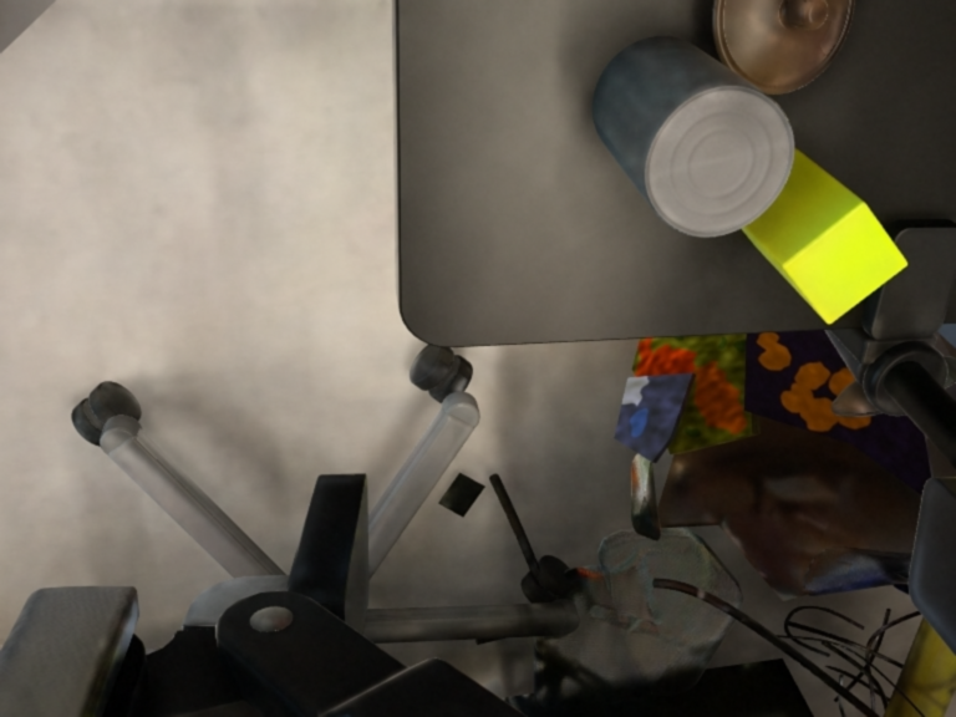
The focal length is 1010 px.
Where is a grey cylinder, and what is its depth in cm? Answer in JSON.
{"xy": [725, 136], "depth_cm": 27.7}
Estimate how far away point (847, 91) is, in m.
0.341
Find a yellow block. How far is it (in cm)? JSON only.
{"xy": [799, 225], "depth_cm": 30.9}
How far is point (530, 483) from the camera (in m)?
1.324
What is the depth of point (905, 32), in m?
0.334
